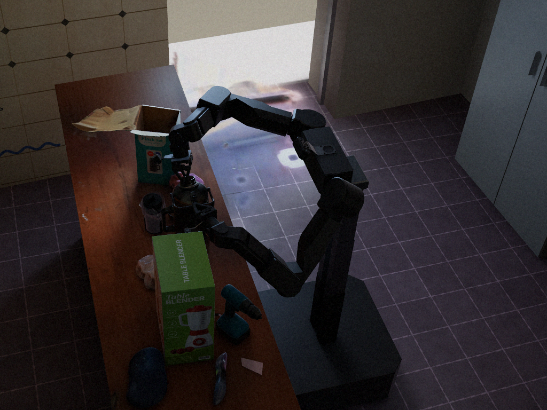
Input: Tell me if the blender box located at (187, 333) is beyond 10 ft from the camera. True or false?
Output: false
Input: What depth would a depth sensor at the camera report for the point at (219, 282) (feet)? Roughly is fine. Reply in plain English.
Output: Somewhere near 9 ft.
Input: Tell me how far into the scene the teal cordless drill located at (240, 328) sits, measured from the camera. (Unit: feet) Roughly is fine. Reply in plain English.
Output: Roughly 9 ft from the viewpoint.
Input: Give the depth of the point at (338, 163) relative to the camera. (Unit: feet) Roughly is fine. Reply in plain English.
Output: Maybe 9 ft.
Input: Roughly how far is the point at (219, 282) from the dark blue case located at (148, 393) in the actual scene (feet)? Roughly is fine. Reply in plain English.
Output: approx 2 ft
